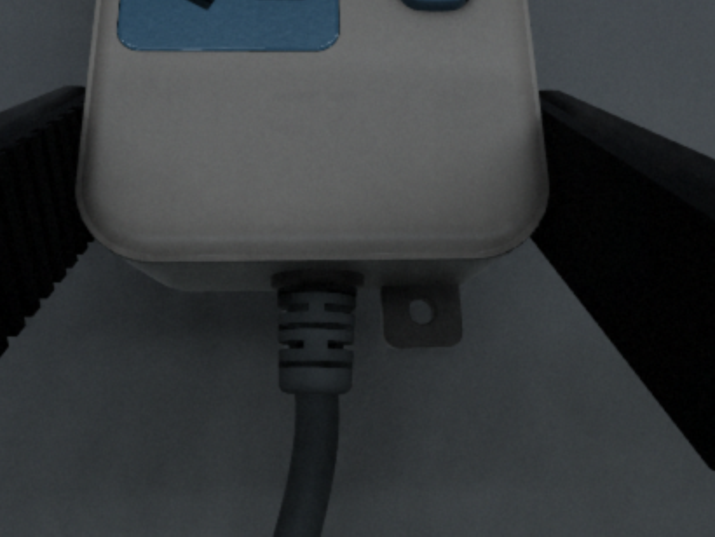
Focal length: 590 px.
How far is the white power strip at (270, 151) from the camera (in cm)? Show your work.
Real size ≈ 6.8 cm
Edges: (78, 151), (545, 151)
Apparent size = 545 - 78 = 467 px
Distance from the camera = focal length · real size / apparent size = 590 · 6.8 / 467 = 8.6 cm
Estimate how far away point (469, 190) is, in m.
0.084
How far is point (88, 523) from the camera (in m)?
0.139
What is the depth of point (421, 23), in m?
0.092
